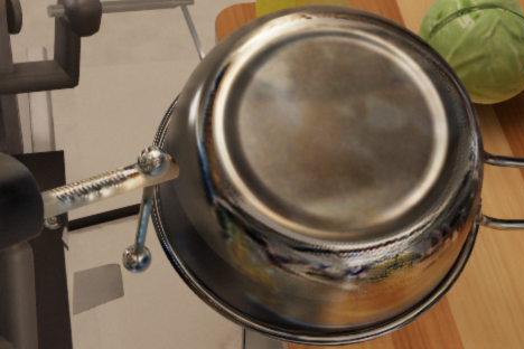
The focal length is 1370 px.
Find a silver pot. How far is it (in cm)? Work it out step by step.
Position in the image: (362, 247)
Edges: (213, 310), (451, 66)
Size in pixels = √((451 − 213)² + (310 − 66)²) = 341 px
Physical size ≈ 12.2 cm
Distance = focal length × physical size ÷ size in pixels = 1370 × 12.2 ÷ 341 = 49.0 cm
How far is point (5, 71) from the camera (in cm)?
61.0
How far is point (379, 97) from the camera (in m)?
0.48
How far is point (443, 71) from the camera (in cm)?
49.3
